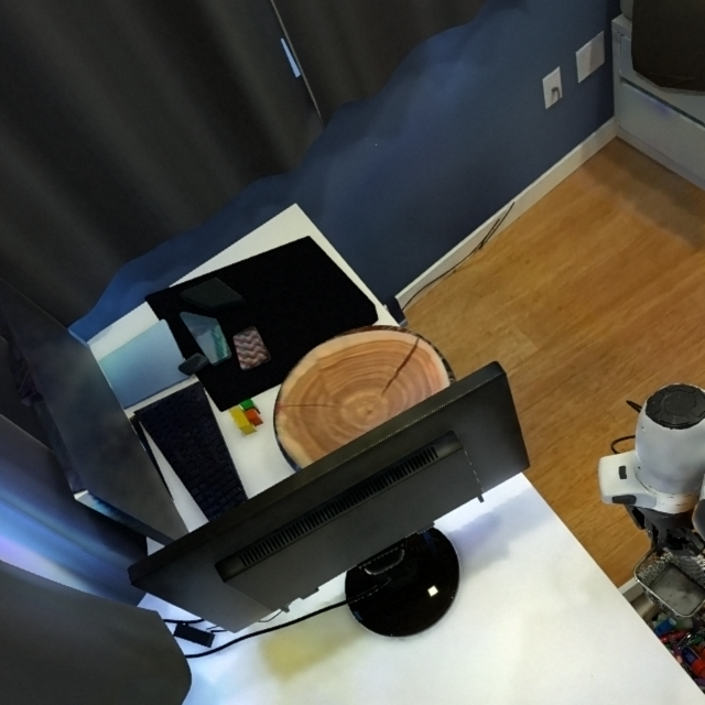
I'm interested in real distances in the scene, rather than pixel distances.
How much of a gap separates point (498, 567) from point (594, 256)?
1.449 meters

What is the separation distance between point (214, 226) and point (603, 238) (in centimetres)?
130.9

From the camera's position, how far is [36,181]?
1.482m

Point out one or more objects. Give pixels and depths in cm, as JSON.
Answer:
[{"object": "black keyboard", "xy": [220, 485], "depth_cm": 146.9}, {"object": "black mesh pen holder", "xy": [670, 592], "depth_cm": 115.3}, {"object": "black monitor", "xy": [215, 562], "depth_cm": 98.7}]

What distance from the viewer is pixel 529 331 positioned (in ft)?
7.628

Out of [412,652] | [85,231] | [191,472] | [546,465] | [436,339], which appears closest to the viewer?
[412,652]

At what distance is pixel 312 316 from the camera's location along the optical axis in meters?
1.655

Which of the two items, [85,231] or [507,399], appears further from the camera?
[85,231]

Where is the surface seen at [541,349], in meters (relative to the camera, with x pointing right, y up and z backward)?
(0.585, 0.009, -2.276)

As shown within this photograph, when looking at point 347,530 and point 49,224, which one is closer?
point 347,530

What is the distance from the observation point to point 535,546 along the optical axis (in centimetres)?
124.0

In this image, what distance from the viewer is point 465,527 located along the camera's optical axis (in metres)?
1.295

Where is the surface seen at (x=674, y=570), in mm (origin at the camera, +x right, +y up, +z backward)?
(512, -346, -1168)

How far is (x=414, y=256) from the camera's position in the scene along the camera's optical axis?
2.395 metres

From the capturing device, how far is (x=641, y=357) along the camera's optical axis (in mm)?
2162

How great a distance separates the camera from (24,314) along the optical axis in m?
1.451

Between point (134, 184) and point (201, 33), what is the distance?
1.130 ft

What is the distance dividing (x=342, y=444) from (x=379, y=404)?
104mm
